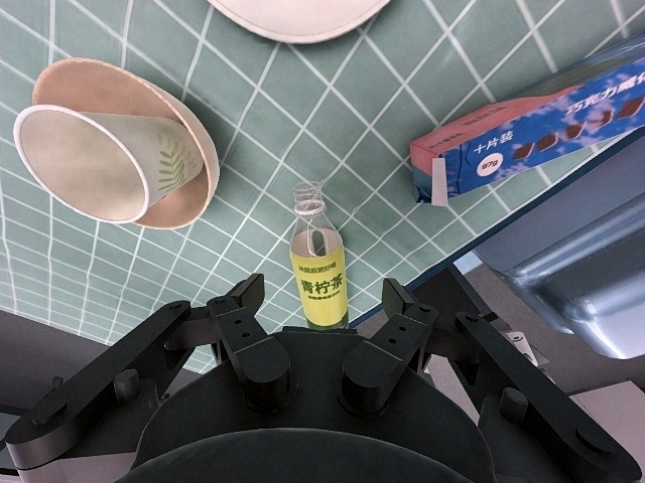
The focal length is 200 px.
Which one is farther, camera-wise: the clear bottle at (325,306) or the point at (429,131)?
the clear bottle at (325,306)
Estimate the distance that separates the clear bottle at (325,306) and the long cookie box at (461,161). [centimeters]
~18.5 centimeters
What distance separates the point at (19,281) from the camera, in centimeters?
~30.9 centimeters
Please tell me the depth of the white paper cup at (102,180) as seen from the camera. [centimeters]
~15.5 centimeters
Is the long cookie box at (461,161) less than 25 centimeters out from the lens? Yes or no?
yes
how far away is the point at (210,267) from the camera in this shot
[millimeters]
~282 millimeters
